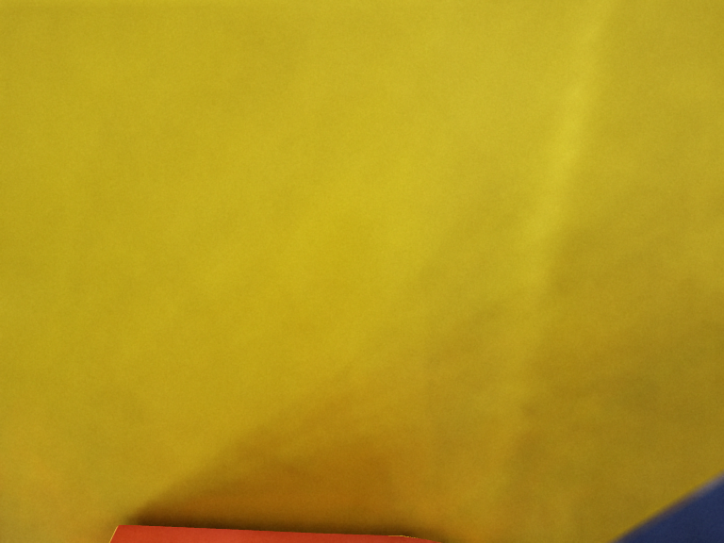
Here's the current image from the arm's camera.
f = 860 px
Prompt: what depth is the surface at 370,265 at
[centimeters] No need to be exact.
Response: 8

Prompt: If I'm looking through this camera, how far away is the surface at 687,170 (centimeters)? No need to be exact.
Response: 8

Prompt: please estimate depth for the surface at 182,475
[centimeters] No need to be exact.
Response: 9

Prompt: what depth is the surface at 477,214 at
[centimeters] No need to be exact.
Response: 8

